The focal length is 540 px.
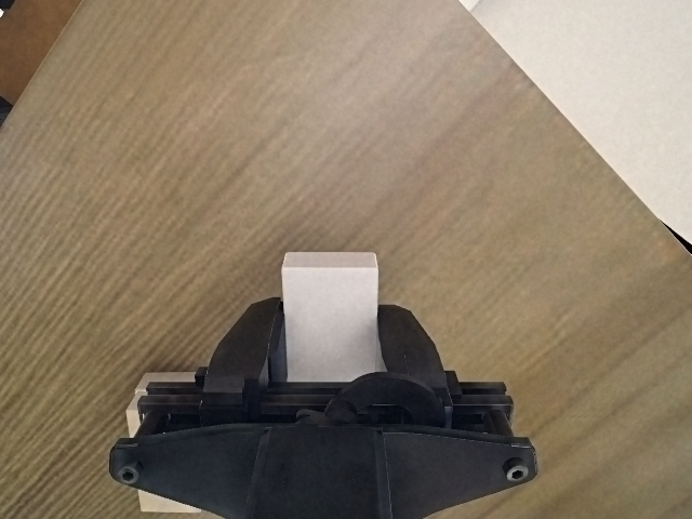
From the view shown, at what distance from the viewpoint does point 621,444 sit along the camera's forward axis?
11.14 inches

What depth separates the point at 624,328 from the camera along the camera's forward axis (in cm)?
25.8

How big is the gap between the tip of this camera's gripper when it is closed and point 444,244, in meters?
0.079

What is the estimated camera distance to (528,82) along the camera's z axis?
0.713 ft

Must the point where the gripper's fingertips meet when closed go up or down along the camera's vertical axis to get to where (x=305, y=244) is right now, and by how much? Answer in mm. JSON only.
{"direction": "up", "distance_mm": 31}

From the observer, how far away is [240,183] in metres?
0.233

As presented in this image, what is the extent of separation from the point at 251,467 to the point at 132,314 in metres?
0.152

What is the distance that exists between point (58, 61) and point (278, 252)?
0.383 ft

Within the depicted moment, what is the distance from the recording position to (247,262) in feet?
0.809

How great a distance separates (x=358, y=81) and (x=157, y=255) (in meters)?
0.118

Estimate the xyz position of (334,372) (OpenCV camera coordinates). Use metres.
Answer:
(-0.004, 0.038, 0.182)

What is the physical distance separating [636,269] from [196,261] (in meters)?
0.201

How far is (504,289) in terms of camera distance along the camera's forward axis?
251mm

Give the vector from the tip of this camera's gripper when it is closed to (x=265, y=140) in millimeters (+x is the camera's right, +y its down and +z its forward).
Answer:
(-29, -75, 37)

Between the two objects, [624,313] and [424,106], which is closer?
[424,106]

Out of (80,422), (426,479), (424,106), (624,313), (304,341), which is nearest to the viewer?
(426,479)

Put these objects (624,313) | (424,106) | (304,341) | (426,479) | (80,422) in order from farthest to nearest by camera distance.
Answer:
(80,422) → (624,313) → (424,106) → (304,341) → (426,479)

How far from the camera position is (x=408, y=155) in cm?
22.8

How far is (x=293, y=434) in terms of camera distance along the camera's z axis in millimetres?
122

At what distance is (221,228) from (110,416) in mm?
121

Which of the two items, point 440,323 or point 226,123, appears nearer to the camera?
point 226,123

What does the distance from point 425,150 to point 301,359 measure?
0.341ft

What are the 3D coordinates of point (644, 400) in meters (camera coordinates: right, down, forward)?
(0.151, 0.071, 0.273)

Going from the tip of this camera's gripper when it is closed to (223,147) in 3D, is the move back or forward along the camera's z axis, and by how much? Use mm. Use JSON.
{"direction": "forward", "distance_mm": 39}

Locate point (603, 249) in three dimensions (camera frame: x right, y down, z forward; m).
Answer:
(0.116, -0.005, 0.243)

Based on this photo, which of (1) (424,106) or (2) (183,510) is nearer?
(1) (424,106)

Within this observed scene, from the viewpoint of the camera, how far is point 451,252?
0.244m
